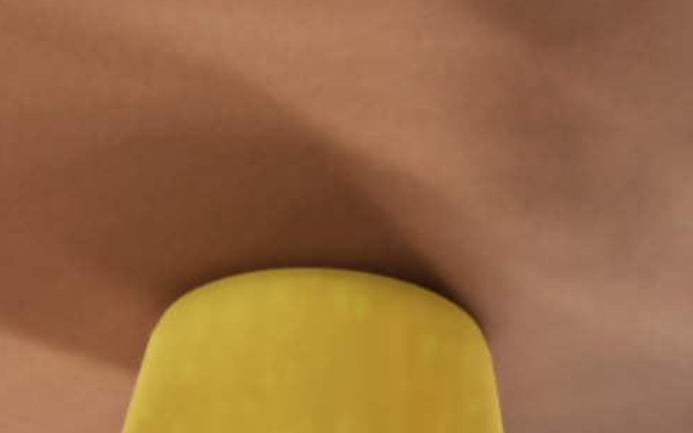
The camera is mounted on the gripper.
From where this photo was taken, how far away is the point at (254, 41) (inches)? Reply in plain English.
The point at (254, 41) sits about 5.0 in away.
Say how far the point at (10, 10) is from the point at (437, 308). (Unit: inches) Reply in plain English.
Roughly 3.0 in.
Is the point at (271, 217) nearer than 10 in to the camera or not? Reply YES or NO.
YES
